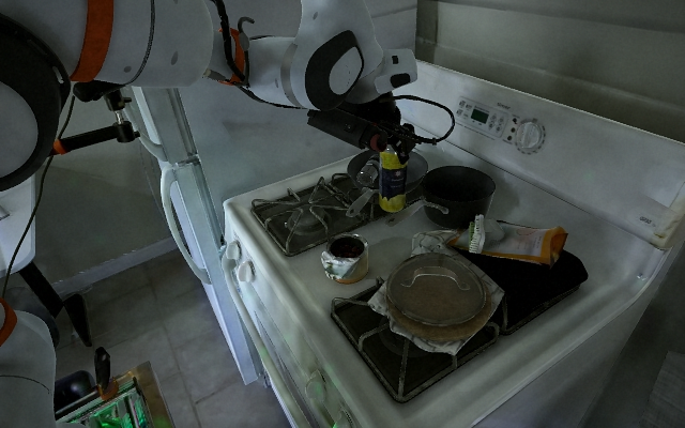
How much distance separates the camera from the grate @ <447, 370>?
25.1 inches
how far away is the spot at pixel <193, 149> from the camera in this shot
40.1 inches
Which is nearer to the camera, would you say: the dark pan @ <465, 194> or the spot at pixel <457, 278>?
The spot at pixel <457, 278>
What depth would a depth sensor at the camera report for the control knob @ <528, 135>?
31.9 inches
Which sits closer to the camera, the spot at pixel <31, 55> or the glass lid @ <417, 281>, in this frame?
The spot at pixel <31, 55>
The spot at pixel <61, 57> closer than the scrubbing brush @ <475, 243>? Write 1 for yes and 0 for no.
1
In three-dimensional space, how far apart are the dark pan @ <465, 194> and the scrubbing brush @ <475, 243>?
10.8 inches
